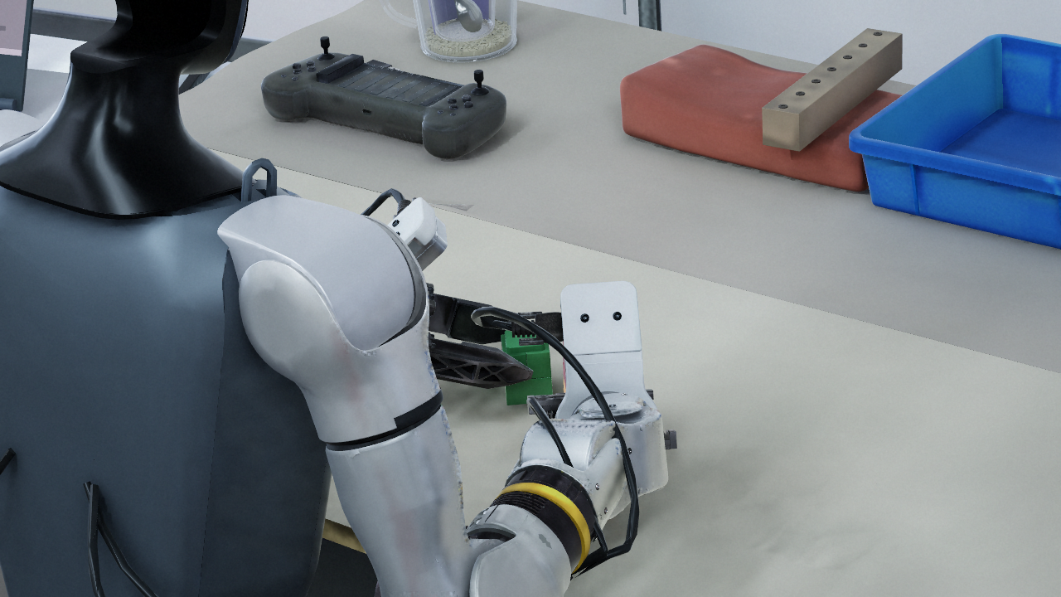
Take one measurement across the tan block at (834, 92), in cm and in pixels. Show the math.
Actual size ≈ 4.4 cm
Opposite edges: (815, 67), (849, 110)
Size in the image = √((849 - 815)² + (110 - 67)²) = 55 px
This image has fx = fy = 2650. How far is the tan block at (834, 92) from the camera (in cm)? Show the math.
Distance = focal length × actual size / size in the image = 2650 × 4.4 / 55 = 212.0 cm
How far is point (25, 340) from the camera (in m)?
1.432
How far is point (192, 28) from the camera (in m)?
1.459
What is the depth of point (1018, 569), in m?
1.585
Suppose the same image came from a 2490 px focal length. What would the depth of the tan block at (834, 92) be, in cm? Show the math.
Distance = focal length × actual size / size in the image = 2490 × 4.4 / 55 = 199.2 cm
